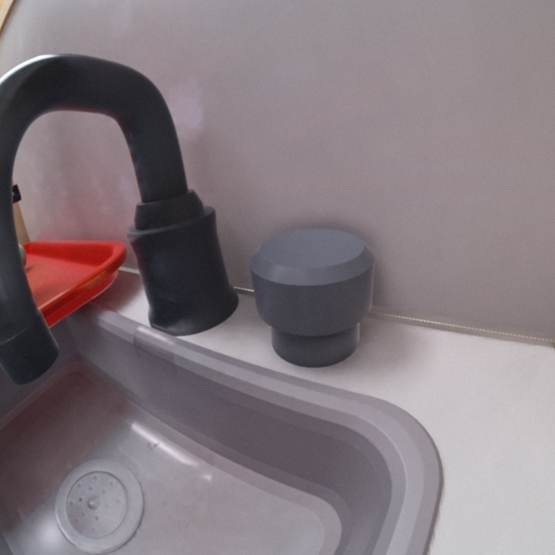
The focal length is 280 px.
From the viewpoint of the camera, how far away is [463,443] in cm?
6.6

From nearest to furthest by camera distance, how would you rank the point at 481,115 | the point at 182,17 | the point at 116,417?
the point at 481,115 → the point at 182,17 → the point at 116,417

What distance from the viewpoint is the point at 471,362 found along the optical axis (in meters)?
0.096

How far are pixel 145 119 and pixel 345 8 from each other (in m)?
0.096

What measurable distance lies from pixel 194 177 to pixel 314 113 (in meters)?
0.078

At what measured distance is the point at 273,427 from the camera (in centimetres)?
9.8

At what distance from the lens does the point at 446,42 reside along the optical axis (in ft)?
0.221

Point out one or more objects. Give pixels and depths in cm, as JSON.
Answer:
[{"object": "tap knob", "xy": [290, 296], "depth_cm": 9.1}]

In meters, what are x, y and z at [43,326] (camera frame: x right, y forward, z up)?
(-0.083, 0.076, -0.017)

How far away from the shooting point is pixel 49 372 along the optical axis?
183mm

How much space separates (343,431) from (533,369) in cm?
8.9

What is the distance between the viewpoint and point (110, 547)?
0.249ft

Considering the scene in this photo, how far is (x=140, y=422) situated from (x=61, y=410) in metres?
0.078

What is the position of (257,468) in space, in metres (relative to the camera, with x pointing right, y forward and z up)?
(-0.010, 0.118, -0.094)

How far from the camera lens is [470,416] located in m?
0.074

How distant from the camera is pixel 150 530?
0.296ft

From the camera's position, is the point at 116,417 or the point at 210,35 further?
the point at 116,417
